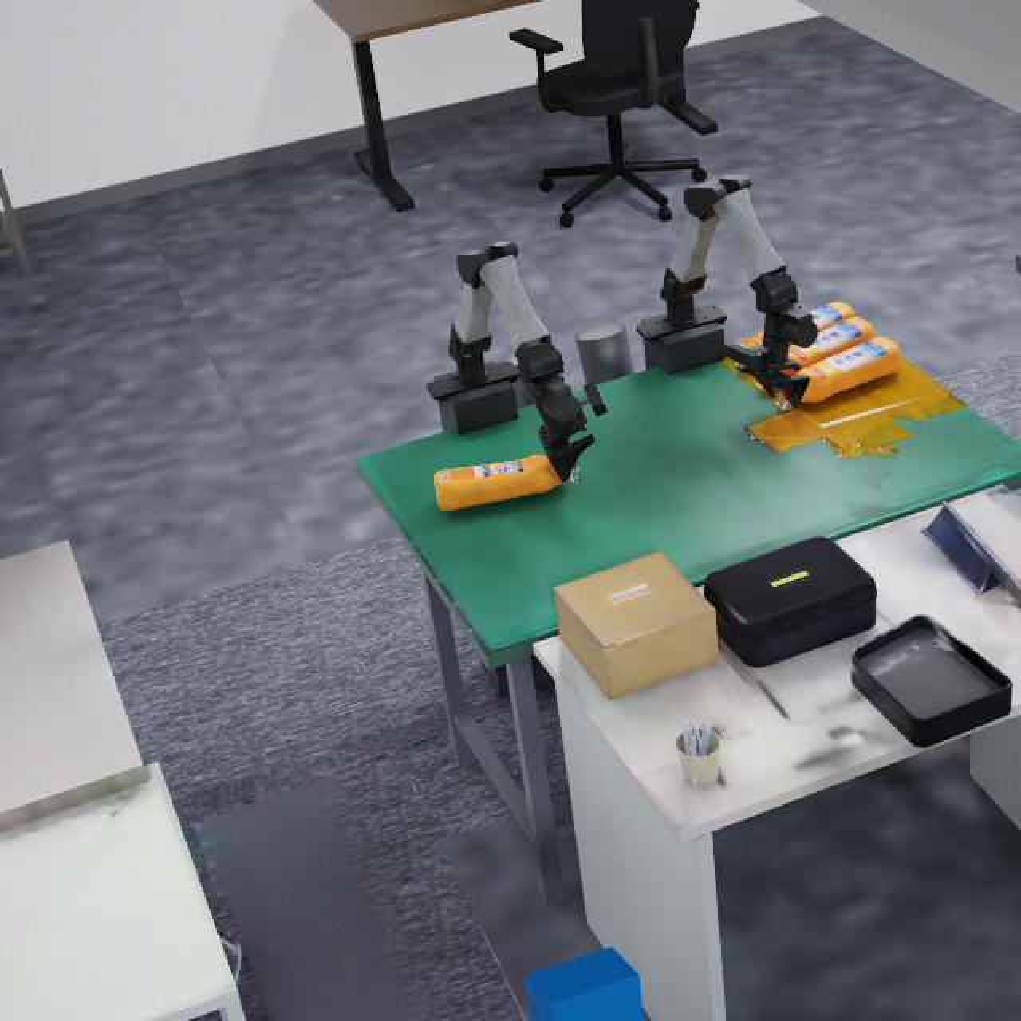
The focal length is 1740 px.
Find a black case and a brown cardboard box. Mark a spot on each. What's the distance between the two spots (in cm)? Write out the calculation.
Black case: at (825, 600), depth ≈ 299.1 cm
Brown cardboard box: at (597, 611), depth ≈ 300.8 cm
Gap in the image plane ≈ 39.2 cm
Depth gap = 300.8 - 299.1 = 1.7 cm
Straight-line distance = √(gap in the image plane² + depth gap²) = √(39.2² + 1.7²) = 39.2 cm
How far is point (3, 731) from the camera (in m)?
3.056
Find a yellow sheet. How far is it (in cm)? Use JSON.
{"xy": [898, 391], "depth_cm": 370.6}
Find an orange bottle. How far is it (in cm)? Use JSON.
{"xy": [463, 479], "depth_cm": 349.8}
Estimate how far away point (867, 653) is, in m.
2.943
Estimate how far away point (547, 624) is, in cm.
316.7
